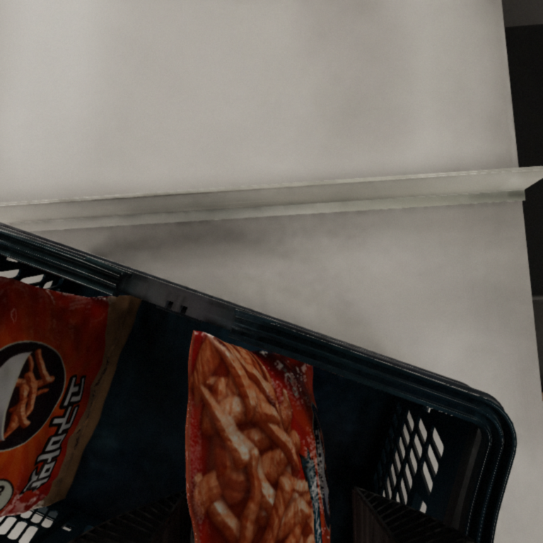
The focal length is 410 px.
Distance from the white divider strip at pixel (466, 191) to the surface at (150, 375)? I'd say 30.0cm.
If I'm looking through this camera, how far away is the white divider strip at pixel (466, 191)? Somewhere near 33.8cm.
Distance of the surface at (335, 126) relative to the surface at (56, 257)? About 25.8cm apart.
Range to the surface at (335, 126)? About 36.0cm.
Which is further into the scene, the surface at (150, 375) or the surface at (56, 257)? The surface at (150, 375).
